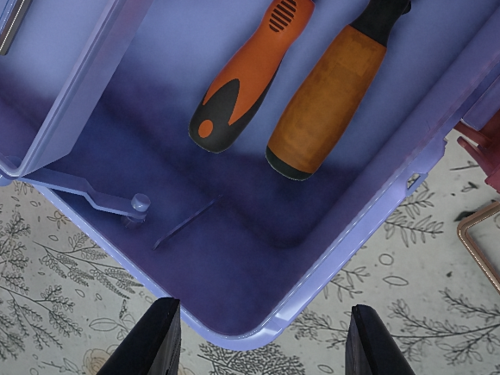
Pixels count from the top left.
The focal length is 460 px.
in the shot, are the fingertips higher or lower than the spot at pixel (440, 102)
The fingertips are lower in the shot.
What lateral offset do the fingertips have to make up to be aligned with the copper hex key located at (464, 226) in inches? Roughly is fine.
Around 3 inches right.
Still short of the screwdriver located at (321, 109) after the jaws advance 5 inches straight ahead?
no
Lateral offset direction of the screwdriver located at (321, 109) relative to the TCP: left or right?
For the screwdriver located at (321, 109), it's right.
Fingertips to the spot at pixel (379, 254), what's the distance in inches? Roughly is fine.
5 inches.
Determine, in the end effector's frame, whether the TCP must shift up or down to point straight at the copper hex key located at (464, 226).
It's down.
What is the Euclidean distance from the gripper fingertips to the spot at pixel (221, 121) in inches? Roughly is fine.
I'd put it at 4 inches.
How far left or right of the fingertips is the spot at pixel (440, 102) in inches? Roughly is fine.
Close to 2 inches right.
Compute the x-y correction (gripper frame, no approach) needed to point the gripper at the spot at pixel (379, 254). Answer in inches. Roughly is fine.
The gripper should go 2 inches right and 3 inches down.
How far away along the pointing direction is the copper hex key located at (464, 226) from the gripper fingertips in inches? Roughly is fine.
4 inches more.
